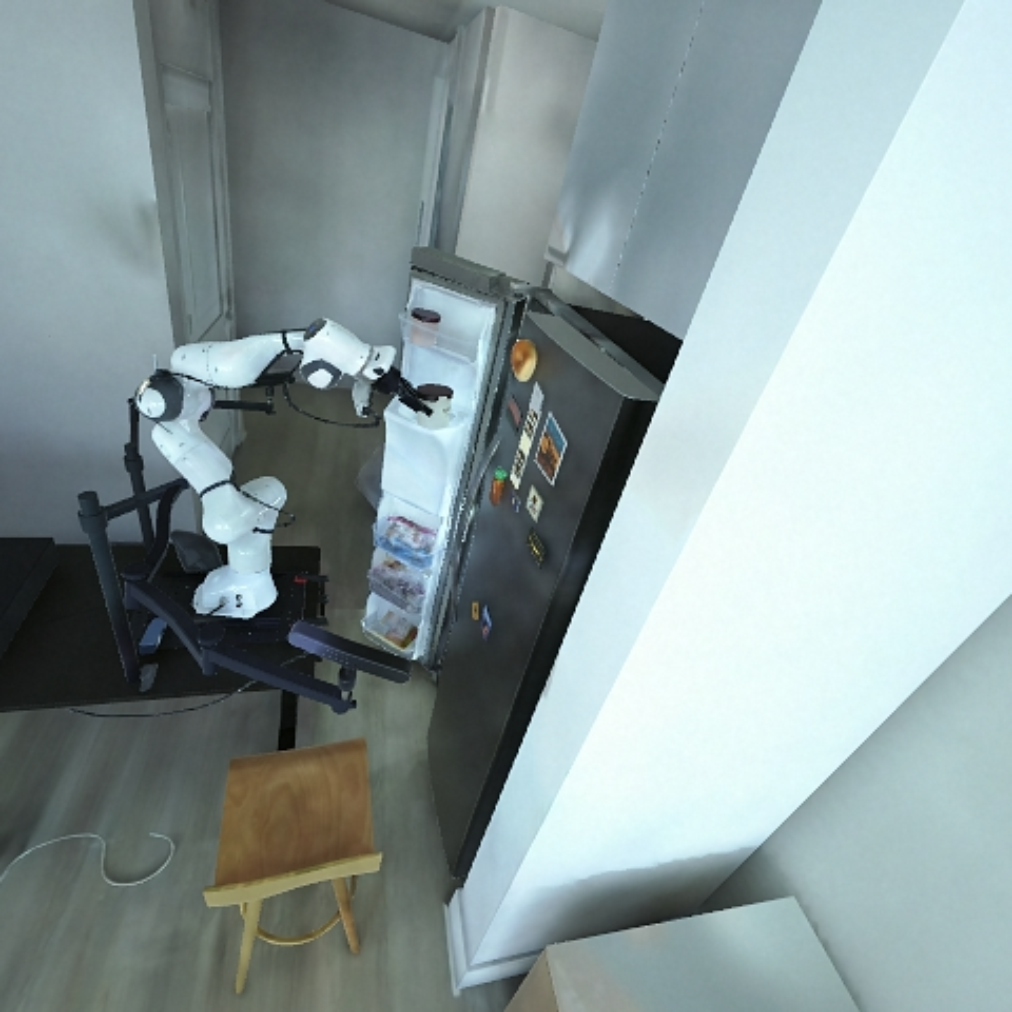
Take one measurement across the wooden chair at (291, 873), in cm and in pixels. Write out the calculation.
Real size ≈ 53.1 cm
Endpoints: (276, 752), (301, 944)
Apparent size = √((301 − 276)² + (944 − 752)²) = 194 px
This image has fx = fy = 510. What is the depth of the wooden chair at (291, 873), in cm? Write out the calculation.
Depth = focal length × real size / apparent size = 510 × 53.1 / 194 = 139.6 cm
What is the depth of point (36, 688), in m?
1.266
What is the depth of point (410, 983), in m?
1.519
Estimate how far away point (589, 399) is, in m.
0.912
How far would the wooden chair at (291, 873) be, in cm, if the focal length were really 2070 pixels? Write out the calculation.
Depth = focal length × real size / apparent size = 2070 × 53.1 / 194 = 566.6 cm
